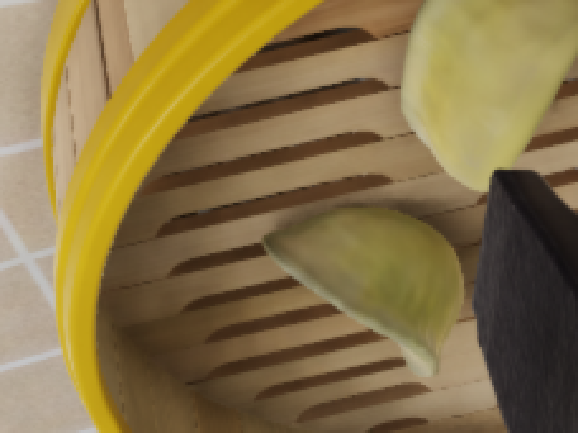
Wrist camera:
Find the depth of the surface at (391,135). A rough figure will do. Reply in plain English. About 29 cm.
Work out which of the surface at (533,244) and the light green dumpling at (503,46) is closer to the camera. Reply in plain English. The nearer one is the surface at (533,244).
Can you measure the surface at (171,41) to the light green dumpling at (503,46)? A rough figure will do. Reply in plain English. About 7 cm apart.
